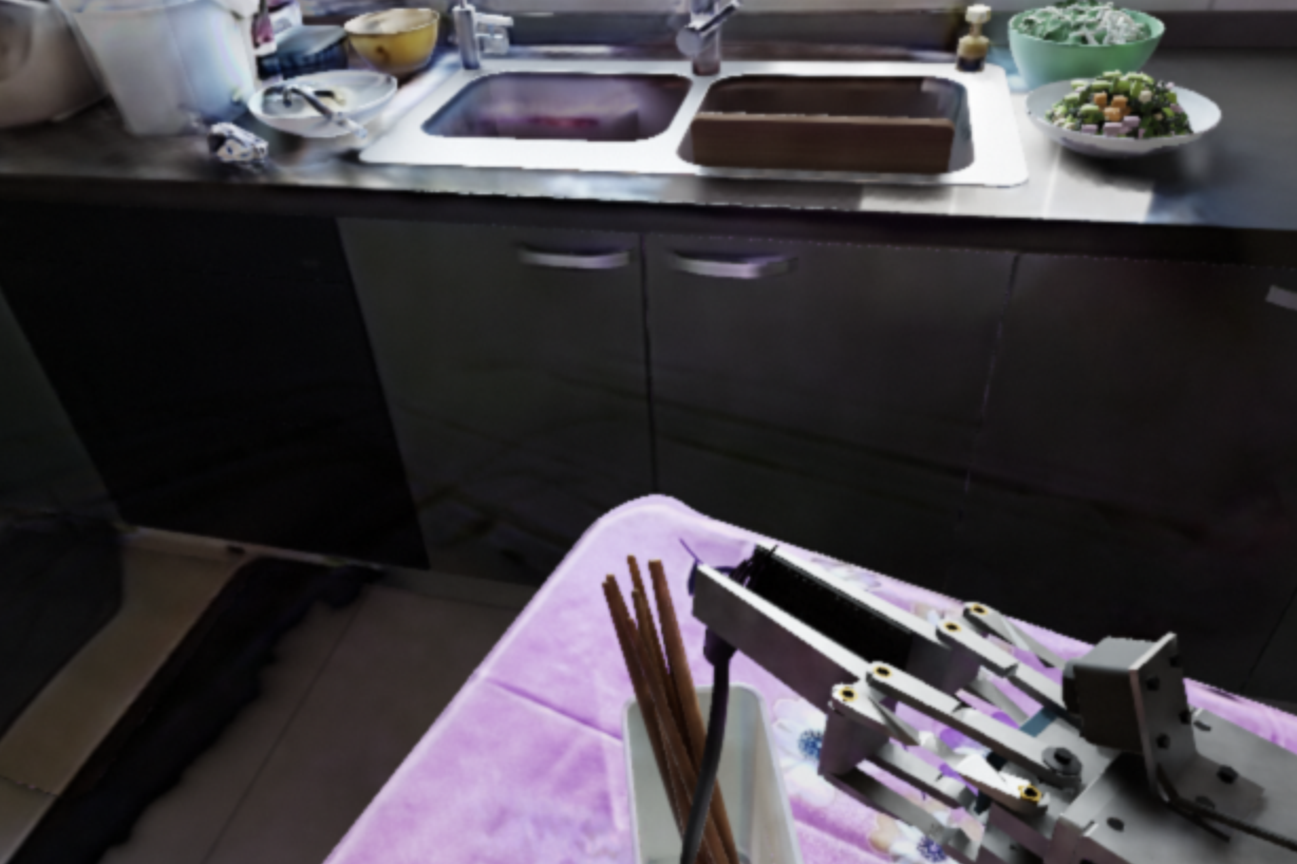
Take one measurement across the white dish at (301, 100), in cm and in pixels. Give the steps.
Actual span ~ 20.5 cm
Edges: (247, 104), (388, 104)
Span in the image = 388 - 247 = 141 px
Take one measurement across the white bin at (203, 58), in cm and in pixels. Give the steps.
Actual span ~ 24.8 cm
Edges: (92, 53), (268, 9)
Span in the image = sqrt((268 - 92)**2 + (53 - 9)**2) = 181 px
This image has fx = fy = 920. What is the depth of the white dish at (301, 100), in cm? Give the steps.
Depth = focal length * actual span / span in the image = 920 * 20.5 / 141 = 133.8 cm
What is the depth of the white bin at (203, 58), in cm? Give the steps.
Depth = focal length * actual span / span in the image = 920 * 24.8 / 181 = 126.1 cm
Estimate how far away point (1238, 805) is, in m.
0.240
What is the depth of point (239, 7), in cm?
131.9
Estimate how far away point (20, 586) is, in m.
1.798
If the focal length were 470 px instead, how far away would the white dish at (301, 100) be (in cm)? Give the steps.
Depth = focal length * actual span / span in the image = 470 * 20.5 / 141 = 68.3 cm
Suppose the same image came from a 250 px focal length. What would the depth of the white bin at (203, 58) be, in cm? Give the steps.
Depth = focal length * actual span / span in the image = 250 * 24.8 / 181 = 34.3 cm
